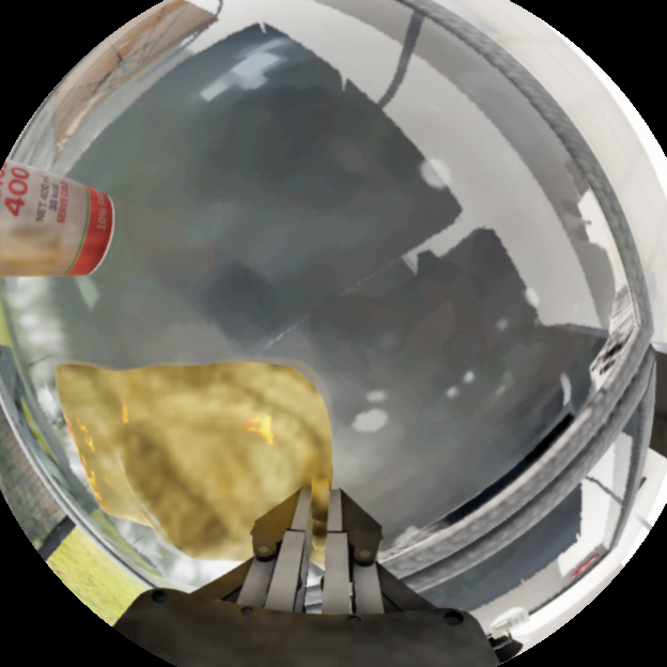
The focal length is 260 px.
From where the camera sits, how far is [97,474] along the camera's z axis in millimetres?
142

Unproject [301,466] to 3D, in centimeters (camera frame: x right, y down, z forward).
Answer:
(-1.7, 7.0, 12.2)

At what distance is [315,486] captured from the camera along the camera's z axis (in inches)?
4.42

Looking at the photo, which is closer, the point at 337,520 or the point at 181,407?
the point at 337,520

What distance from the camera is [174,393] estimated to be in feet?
0.406

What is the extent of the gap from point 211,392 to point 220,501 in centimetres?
8.0

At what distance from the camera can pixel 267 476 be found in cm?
12.5

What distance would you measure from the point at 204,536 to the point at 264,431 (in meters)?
0.103

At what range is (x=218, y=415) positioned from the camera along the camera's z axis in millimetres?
125

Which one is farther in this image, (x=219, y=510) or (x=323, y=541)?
(x=219, y=510)

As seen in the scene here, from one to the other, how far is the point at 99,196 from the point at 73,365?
131 mm

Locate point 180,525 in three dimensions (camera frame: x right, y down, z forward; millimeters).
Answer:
(-104, 130, 117)

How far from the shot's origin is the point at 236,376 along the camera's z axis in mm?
120

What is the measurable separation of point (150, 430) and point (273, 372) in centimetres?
10.3

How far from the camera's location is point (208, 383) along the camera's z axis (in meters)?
0.122

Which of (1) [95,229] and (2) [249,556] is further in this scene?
(2) [249,556]

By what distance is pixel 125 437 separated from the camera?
0.127 meters
